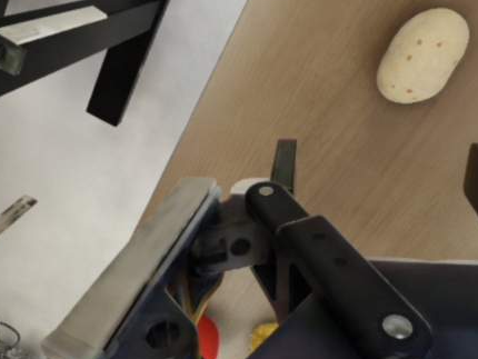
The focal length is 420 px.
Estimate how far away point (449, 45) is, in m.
0.237
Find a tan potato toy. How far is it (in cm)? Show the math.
Location: (399, 72)
Opposite edges: (394, 101), (450, 10)
Span in the image = sqrt((450 - 394)**2 + (101 - 10)**2) = 107 px
Actual span ~ 6.0 cm
Depth = focal length * actual span / span in the image = 420 * 6.0 / 107 = 23.6 cm
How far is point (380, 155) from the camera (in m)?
0.306
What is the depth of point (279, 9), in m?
0.270
